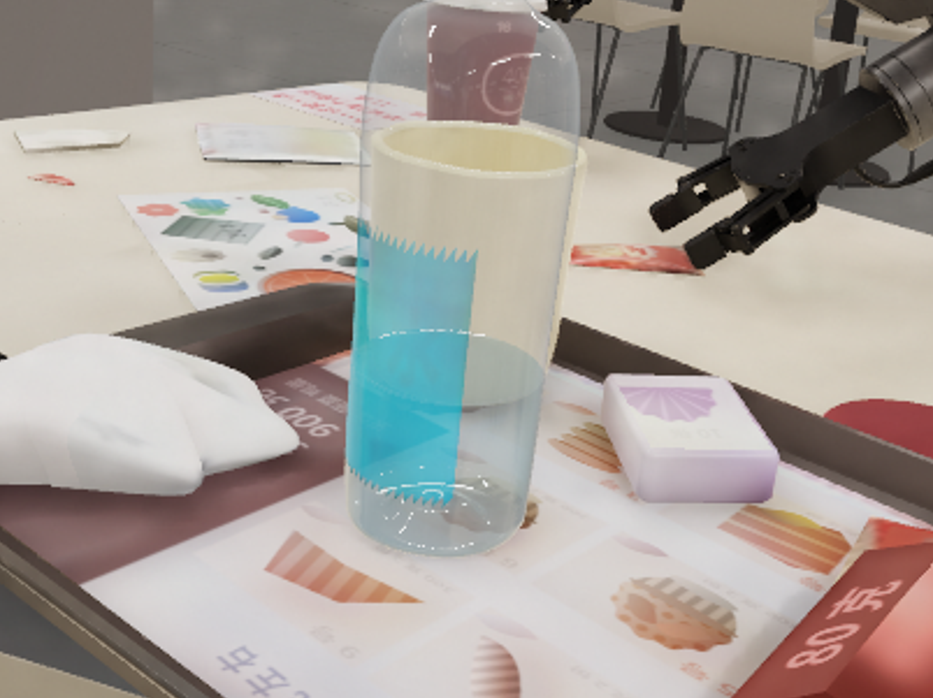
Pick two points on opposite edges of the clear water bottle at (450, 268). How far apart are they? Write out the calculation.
Actual size ~ 6.4 cm
Opposite edges: (357, 260), (558, 279)
Size in the image = sqrt((558 - 357)**2 + (279 - 260)**2) = 202 px
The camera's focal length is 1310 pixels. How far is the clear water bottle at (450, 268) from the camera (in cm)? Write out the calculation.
Distance = focal length * actual size / size in the image = 1310 * 6.4 / 202 = 41.5 cm
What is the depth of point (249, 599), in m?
0.404
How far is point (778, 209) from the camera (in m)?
0.743
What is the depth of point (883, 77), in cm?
76.6
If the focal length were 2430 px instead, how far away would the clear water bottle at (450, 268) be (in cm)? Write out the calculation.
Distance = focal length * actual size / size in the image = 2430 * 6.4 / 202 = 77.0 cm
